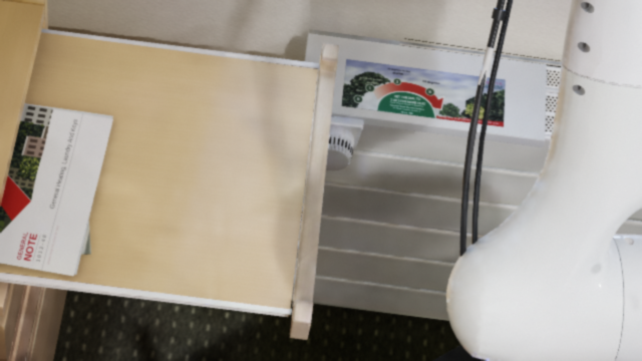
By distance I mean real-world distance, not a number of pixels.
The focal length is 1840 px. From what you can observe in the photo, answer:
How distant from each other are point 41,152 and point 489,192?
1.982 feet

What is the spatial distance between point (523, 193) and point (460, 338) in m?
0.905

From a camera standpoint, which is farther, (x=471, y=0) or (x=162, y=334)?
(x=162, y=334)

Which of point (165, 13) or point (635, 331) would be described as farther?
point (165, 13)

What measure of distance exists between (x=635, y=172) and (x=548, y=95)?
91.0 cm

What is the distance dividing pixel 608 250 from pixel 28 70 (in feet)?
2.865

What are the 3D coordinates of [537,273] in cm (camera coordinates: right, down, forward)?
(16.6, 7.1, 141.9)

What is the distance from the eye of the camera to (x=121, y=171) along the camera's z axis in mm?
2056

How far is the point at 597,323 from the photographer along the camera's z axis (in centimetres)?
142.7

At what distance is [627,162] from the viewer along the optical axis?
1387 millimetres

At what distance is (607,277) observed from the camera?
142.8 cm

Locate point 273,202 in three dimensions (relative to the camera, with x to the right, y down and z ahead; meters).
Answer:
(-0.053, 0.024, 2.054)

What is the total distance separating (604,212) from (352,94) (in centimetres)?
88.9

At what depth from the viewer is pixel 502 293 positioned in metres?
1.424

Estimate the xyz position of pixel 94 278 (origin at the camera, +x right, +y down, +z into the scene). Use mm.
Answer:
(-242, 105, 1973)

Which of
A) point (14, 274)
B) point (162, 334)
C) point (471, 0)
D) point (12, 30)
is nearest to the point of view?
point (14, 274)

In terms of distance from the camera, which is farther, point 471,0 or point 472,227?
point 471,0

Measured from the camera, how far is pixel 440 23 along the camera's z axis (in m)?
2.287

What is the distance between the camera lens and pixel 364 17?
2290 millimetres

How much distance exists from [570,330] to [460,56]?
92.9 cm

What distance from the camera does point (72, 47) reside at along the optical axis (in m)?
2.151

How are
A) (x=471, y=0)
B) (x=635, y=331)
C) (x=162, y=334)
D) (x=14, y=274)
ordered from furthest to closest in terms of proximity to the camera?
1. (x=162, y=334)
2. (x=471, y=0)
3. (x=14, y=274)
4. (x=635, y=331)

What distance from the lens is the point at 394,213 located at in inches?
94.63
